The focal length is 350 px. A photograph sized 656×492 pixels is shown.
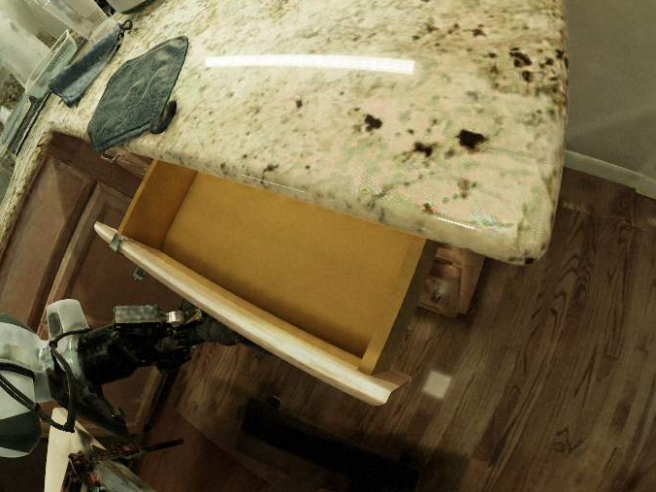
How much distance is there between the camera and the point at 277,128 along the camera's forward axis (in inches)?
11.67

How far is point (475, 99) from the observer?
236 millimetres

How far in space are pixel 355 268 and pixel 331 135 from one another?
186mm

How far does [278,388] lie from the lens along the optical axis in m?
1.162

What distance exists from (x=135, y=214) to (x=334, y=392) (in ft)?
2.880

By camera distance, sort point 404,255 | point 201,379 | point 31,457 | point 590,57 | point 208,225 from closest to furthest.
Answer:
point 404,255
point 208,225
point 590,57
point 31,457
point 201,379

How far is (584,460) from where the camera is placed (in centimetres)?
73.5

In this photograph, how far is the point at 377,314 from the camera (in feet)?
1.279

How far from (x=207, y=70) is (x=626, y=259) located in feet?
4.160

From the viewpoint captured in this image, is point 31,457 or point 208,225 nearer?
point 208,225

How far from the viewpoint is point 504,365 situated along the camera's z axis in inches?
36.81

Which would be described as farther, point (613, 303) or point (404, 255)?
point (613, 303)

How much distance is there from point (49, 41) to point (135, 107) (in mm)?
1085

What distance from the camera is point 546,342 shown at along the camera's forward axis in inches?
35.60

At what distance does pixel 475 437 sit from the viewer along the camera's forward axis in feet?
2.944

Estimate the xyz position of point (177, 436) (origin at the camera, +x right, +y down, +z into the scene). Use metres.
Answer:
(-0.615, 0.826, 1.234)

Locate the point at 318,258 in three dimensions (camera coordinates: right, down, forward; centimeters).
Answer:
(-1.1, 1.6, 43.6)
